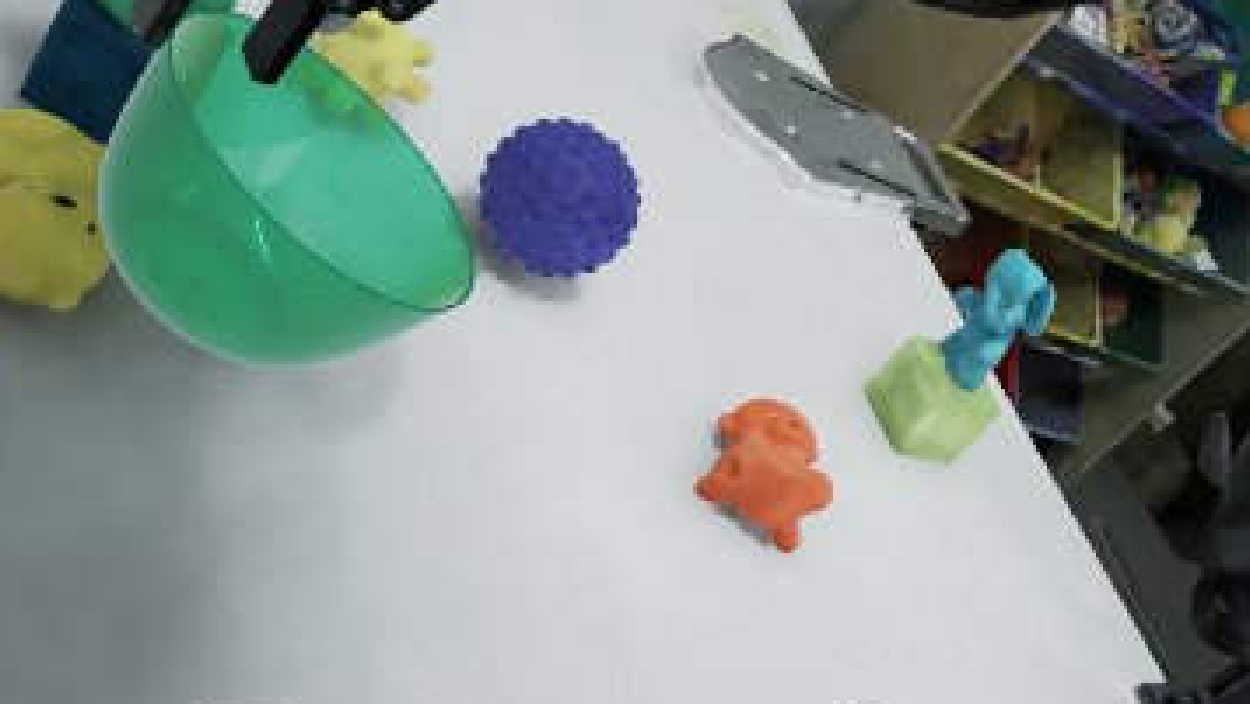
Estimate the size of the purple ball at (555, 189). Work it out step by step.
Actual span ≈ 8.2 cm
Opposite edges: (523, 126), (595, 269)
Apparent span = sqrt((595 - 523)^2 + (269 - 126)^2) = 160 px
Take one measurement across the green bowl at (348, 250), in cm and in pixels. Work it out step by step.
Actual span ≈ 12.9 cm
Opposite edges: (138, 80), (395, 337)
Apparent span = sqrt((395 - 138)^2 + (337 - 80)^2) = 363 px
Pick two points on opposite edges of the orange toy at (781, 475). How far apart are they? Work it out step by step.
Actual span ≈ 6.1 cm
Opposite edges: (728, 441), (826, 504)
Apparent span = sqrt((826 - 728)^2 + (504 - 441)^2) = 117 px
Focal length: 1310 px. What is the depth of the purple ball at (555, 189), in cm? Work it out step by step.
Distance from the camera = focal length * actual span / apparent span = 1310 * 8.2 / 160 = 67.1 cm
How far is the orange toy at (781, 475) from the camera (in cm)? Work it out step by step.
Distance from the camera = focal length * actual span / apparent span = 1310 * 6.1 / 117 = 68.3 cm
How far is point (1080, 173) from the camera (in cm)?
194.3
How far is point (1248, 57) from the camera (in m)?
2.01
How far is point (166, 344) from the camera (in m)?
0.52
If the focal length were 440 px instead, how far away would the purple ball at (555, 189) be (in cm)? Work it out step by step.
Distance from the camera = focal length * actual span / apparent span = 440 * 8.2 / 160 = 22.5 cm
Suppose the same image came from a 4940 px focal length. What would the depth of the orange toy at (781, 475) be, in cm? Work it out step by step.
Distance from the camera = focal length * actual span / apparent span = 4940 * 6.1 / 117 = 257.6 cm
